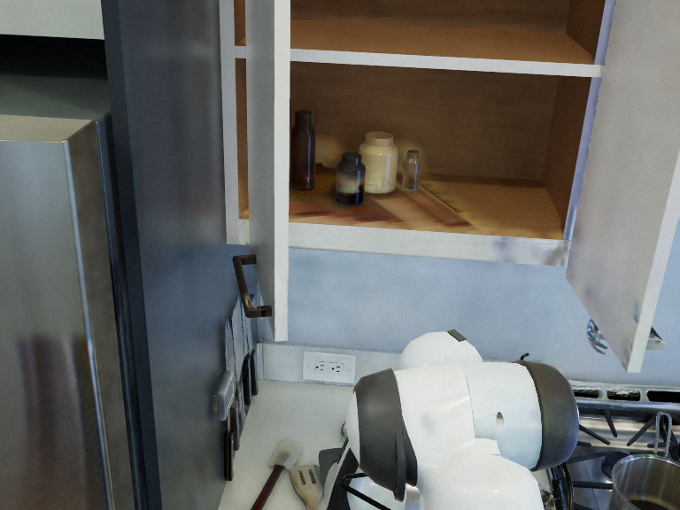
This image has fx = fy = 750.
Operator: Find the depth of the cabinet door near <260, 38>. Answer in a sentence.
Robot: The cabinet door near <260, 38> is at a depth of 97.7 cm.
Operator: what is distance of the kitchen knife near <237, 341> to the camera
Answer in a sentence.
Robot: From the lens, the kitchen knife near <237, 341> is about 147.3 cm away.
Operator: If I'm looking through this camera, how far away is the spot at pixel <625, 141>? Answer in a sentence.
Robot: The distance from the camera to the spot at pixel <625, 141> is 102.7 cm.
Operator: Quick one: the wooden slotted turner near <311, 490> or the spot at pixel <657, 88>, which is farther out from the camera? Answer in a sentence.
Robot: Between the spot at pixel <657, 88> and the wooden slotted turner near <311, 490>, the more distant from the lens is the wooden slotted turner near <311, 490>.
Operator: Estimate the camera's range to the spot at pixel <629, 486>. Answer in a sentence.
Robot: From the look of it, the spot at pixel <629, 486> is 142.6 cm from the camera.
